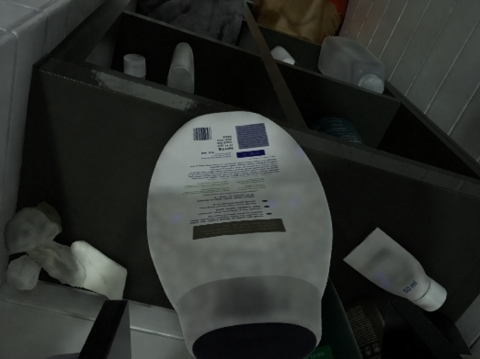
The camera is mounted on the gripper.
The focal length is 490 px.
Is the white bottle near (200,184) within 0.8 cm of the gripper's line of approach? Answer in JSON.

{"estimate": false}

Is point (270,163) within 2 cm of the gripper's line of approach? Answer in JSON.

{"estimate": false}

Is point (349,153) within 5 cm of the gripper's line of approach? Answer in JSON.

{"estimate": false}

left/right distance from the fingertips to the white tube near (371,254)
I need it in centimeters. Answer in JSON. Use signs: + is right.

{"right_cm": 13.7}

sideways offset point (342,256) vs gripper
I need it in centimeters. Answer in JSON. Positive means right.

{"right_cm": 11.3}

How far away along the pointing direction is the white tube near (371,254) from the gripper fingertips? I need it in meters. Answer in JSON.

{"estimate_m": 0.266}

